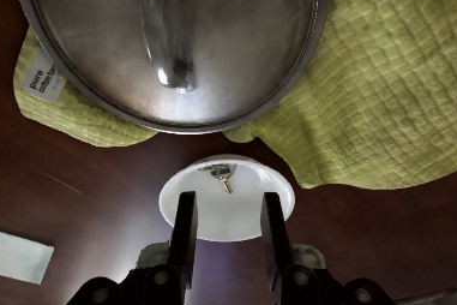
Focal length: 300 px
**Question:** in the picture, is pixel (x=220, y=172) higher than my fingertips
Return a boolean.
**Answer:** true

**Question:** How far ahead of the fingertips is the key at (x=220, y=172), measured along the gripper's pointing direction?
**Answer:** 0.14 m

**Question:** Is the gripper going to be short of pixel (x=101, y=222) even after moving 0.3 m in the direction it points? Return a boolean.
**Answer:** false

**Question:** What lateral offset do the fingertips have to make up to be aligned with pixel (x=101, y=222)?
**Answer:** 0.16 m left

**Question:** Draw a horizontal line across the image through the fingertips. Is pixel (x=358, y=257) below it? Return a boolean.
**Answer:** true

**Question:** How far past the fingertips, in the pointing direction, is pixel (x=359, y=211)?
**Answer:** 0.15 m

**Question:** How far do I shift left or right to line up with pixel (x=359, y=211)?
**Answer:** 0.17 m right

